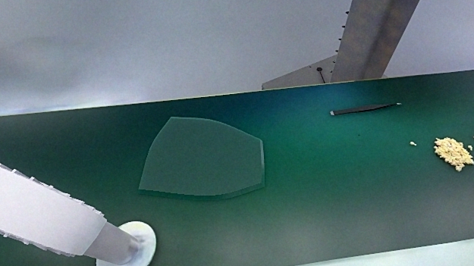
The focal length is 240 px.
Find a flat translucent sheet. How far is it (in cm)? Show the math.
Location: (217, 155)
Endpoints: (147, 154), (263, 165)
Apparent span = √((263 − 147)² + (165 − 154)²) = 117 px
Physical span ≈ 17.8 cm
Depth = focal length × physical span / apparent span = 240 × 17.8 / 117 = 36.5 cm
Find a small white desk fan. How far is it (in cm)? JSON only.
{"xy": [117, 257], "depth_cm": 24.9}
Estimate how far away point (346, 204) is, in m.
0.318
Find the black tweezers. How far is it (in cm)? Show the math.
Location: (358, 109)
Endpoints: (330, 113), (395, 104)
Apparent span = √((395 − 330)² + (113 − 104)²) = 66 px
Physical span ≈ 12.3 cm
Depth = focal length × physical span / apparent span = 240 × 12.3 / 66 = 44.7 cm
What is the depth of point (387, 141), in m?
0.380
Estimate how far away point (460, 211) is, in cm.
31.1
